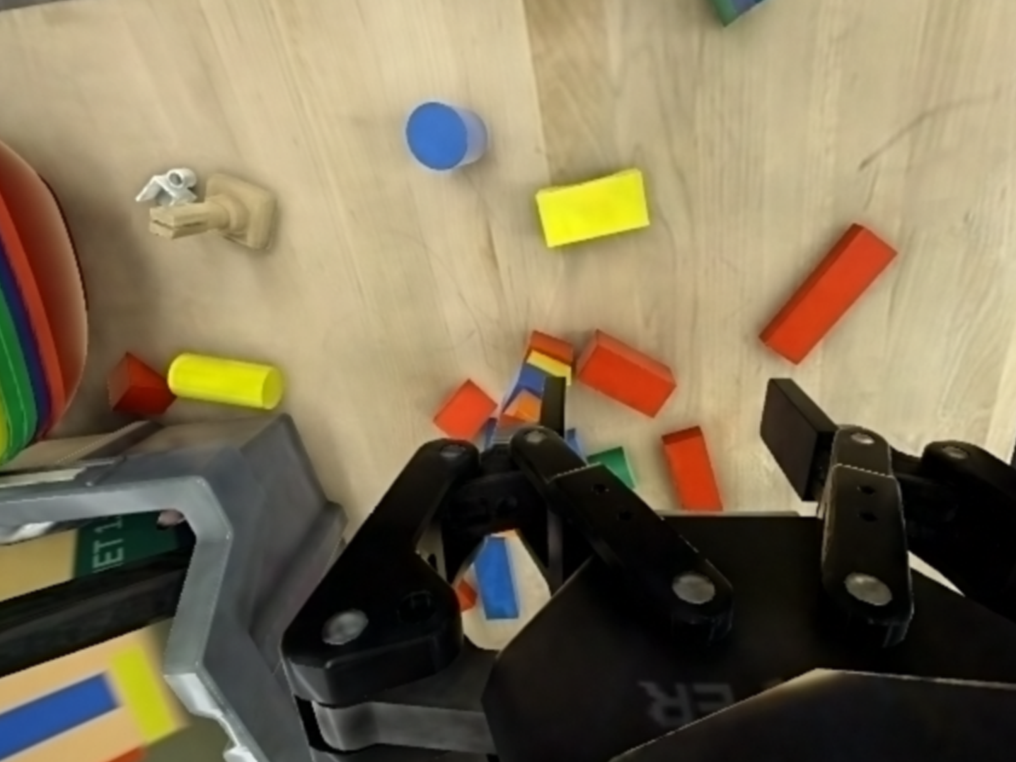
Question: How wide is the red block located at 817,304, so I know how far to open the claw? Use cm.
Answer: 3.3

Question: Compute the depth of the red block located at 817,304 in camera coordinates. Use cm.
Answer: 33.2

